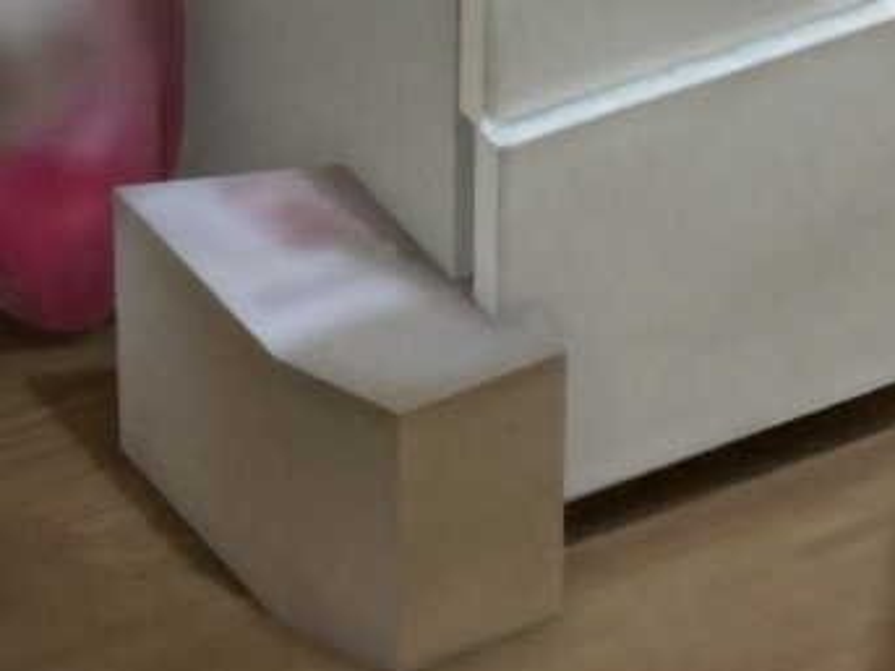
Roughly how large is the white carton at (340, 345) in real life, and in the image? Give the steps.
Real span ~ 18.8 cm
Opposite edges: (335, 164), (350, 654)
Apparent span = sqrt((350 - 335)**2 + (654 - 164)**2) = 490 px
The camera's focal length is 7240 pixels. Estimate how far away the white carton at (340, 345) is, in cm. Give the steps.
Depth = focal length * real span / apparent span = 7240 * 18.8 / 490 = 277.8 cm
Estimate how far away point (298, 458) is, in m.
2.707
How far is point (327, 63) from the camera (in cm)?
275.4
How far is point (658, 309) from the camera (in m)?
2.752
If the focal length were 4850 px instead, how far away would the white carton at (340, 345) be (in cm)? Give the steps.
Depth = focal length * real span / apparent span = 4850 * 18.8 / 490 = 186.1 cm
